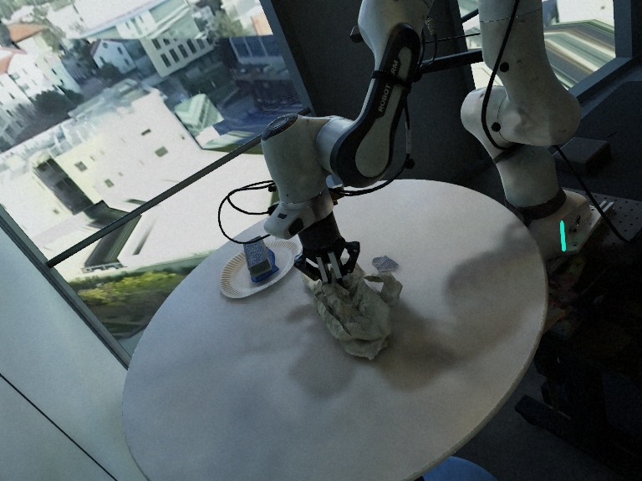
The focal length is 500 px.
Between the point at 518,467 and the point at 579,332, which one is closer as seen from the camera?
the point at 579,332

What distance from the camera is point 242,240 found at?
1402 millimetres

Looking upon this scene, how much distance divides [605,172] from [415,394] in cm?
96.8

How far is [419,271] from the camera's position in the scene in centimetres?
101.4

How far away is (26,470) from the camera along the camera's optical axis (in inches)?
40.18

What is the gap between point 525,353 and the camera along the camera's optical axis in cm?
77.0

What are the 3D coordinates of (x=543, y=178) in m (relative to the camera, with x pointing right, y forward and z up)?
(0.464, 1.035, 0.130)

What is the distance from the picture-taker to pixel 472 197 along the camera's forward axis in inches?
45.27

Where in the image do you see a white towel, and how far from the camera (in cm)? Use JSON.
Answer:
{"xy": [374, 331], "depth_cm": 88.5}

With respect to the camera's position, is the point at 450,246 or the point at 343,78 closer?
the point at 450,246

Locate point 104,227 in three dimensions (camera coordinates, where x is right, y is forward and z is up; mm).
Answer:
(-1004, 2302, 60)

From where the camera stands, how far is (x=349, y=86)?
8.679 ft

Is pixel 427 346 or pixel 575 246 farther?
pixel 575 246

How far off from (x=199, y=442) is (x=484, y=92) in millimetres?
876

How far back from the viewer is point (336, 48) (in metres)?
2.538

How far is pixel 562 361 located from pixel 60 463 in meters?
1.319

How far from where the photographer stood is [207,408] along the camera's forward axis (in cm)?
93.1

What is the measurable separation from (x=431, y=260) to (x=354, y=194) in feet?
0.807
